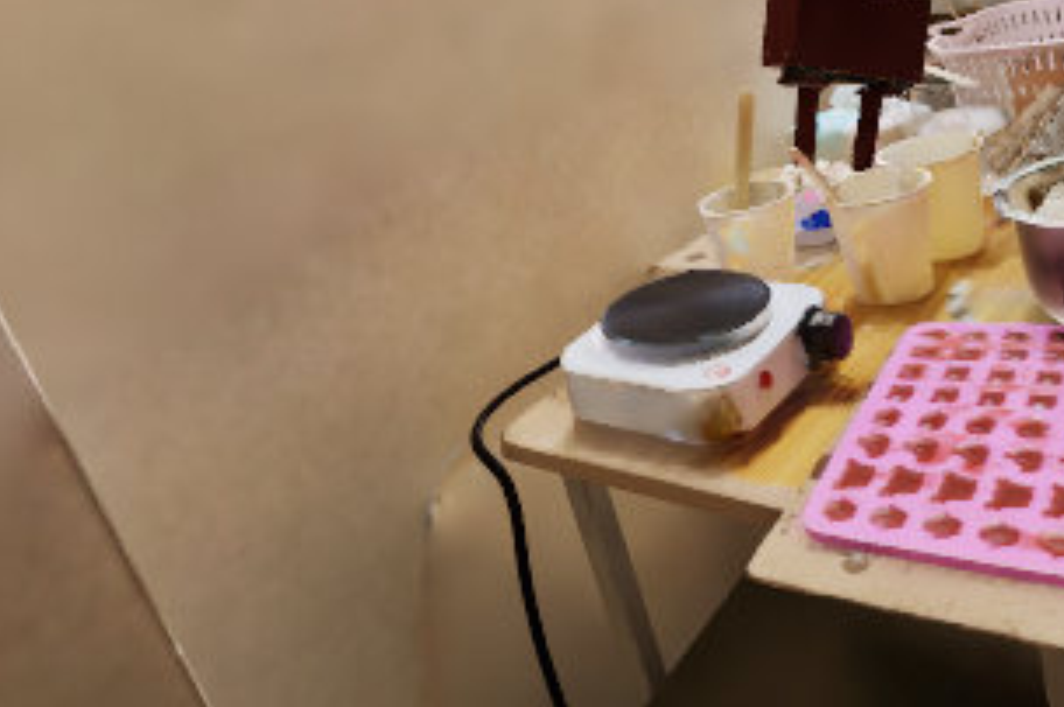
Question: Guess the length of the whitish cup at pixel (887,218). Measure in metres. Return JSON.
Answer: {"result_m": 0.112}

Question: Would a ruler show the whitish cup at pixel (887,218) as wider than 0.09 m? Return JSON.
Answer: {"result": false}

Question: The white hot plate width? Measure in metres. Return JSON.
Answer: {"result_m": 0.195}

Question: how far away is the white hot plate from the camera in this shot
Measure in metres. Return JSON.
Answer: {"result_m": 0.603}

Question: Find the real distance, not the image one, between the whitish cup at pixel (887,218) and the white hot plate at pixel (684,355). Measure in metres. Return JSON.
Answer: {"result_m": 0.197}

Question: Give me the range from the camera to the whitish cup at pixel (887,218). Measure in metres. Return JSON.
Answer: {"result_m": 0.674}

